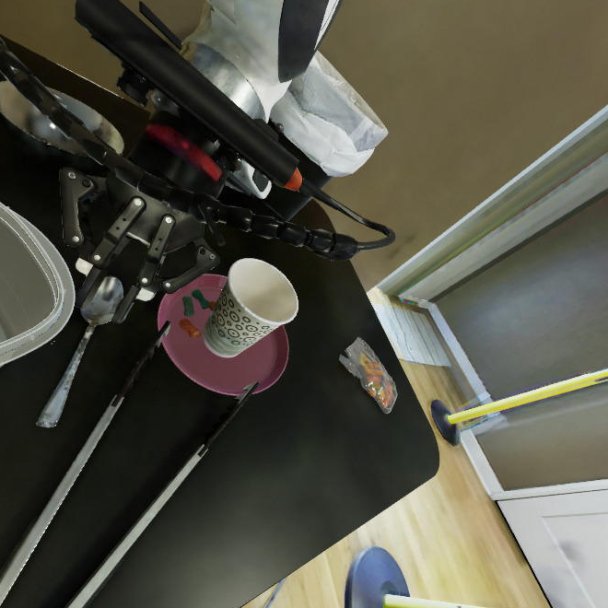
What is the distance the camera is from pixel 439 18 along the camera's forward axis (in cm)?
62.2

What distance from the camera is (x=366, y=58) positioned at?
0.639 metres

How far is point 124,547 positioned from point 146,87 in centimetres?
31.4

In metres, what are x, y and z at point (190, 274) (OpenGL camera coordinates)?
(-0.107, 0.025, -0.255)

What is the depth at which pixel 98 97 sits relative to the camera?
1.673 feet

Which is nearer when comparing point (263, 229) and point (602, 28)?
point (263, 229)

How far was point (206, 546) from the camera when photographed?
23.3cm

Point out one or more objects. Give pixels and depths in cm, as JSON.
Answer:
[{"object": "clear plastic packet", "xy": [376, 380], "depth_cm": 50.6}, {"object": "silver metal spoon", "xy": [110, 295], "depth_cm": 30.6}, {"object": "white patterned paper cup", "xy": [239, 315], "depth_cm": 28.1}]

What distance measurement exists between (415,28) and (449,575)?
2074 millimetres

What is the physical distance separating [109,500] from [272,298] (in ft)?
0.816

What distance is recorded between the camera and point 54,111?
14.0 centimetres

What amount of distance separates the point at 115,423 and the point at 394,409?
46.0cm

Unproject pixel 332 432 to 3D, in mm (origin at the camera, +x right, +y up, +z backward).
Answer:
(41, -194, -397)

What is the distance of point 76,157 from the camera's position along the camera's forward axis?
0.327m

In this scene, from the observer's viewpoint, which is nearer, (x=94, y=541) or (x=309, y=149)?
(x=94, y=541)

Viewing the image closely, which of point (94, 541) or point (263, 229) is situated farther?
point (94, 541)

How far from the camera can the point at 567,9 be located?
2.251 feet

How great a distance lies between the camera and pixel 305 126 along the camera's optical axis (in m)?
0.410
